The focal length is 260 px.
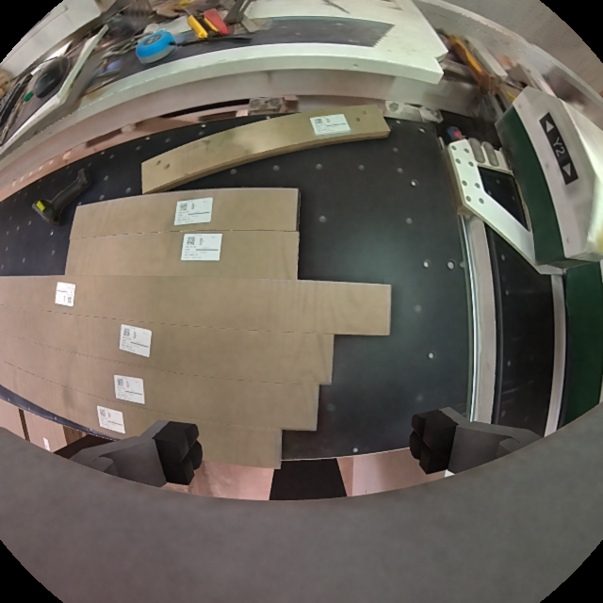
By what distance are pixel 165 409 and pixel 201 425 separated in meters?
0.062

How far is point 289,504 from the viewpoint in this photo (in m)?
0.034

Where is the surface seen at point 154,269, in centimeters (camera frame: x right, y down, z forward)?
(-22.4, -4.8, 36.0)

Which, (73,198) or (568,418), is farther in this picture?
(73,198)

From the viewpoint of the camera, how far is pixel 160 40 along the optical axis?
23.2 centimetres

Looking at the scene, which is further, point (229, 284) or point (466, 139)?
point (466, 139)

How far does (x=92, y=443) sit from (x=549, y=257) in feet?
3.655

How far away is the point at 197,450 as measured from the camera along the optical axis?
7.9cm

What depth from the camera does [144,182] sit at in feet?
1.216

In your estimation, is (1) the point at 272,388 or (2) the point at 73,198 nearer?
(1) the point at 272,388

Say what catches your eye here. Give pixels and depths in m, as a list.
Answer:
- long tan board (160,390): 0.348 m
- tan board strip (298,136): 0.377 m

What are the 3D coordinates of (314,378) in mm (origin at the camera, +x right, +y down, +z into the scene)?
(17, 105, 352)

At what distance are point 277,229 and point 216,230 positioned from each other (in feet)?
0.301

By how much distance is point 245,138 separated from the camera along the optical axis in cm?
37.6

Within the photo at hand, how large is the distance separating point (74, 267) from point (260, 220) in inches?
14.28

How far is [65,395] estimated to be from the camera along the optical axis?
1.125ft

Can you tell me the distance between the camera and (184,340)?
354 mm

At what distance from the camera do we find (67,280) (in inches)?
14.09
